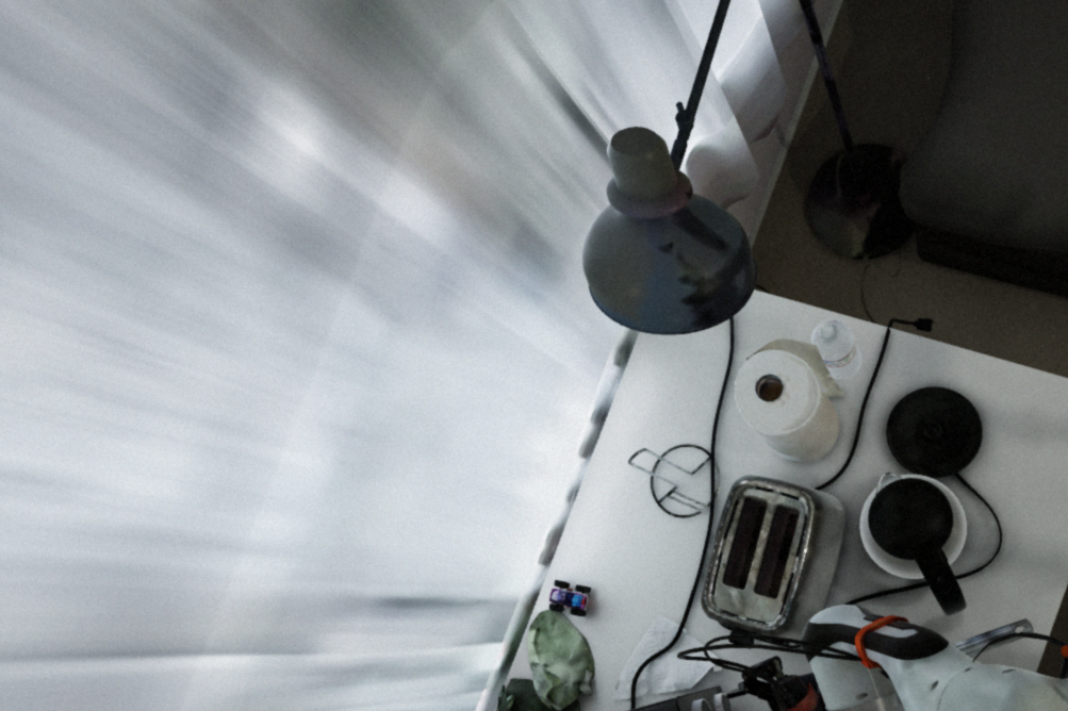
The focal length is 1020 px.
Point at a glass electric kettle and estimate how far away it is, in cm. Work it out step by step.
Location: (922, 540)
Edge pixels: (863, 544), (963, 544)
Size in the image = 963 - 863 = 100 px
Real size ≈ 14.4 cm
Distance from the camera = focal length * real size / size in the image = 1020 * 14.4 / 100 = 146.9 cm
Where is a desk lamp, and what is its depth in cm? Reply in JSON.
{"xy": [631, 276], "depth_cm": 116.7}
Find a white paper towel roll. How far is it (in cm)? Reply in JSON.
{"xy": [791, 395], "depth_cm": 142.2}
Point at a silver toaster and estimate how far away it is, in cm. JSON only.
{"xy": [788, 543], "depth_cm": 160.5}
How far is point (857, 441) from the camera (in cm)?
165.2
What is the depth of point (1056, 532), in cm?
154.5
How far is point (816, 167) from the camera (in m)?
2.546
